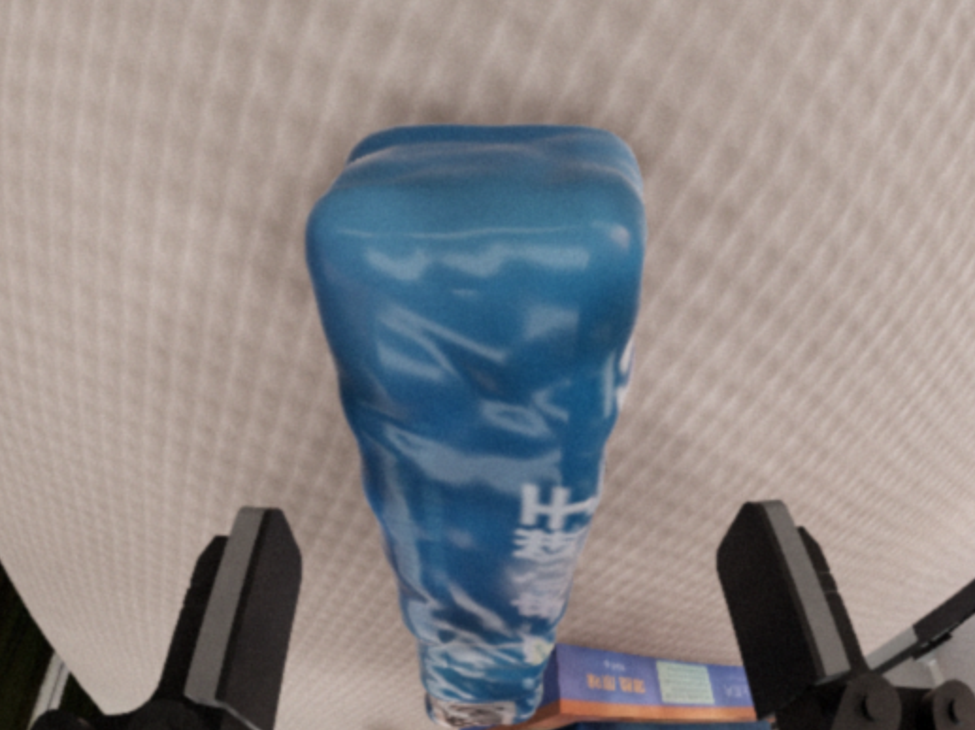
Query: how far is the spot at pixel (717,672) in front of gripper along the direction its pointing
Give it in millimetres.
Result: 34
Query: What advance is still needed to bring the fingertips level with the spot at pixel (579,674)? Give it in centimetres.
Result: 2.4
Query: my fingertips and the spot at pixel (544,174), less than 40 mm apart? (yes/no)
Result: no
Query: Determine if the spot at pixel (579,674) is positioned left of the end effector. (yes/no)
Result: no
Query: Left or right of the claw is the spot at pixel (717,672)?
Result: right
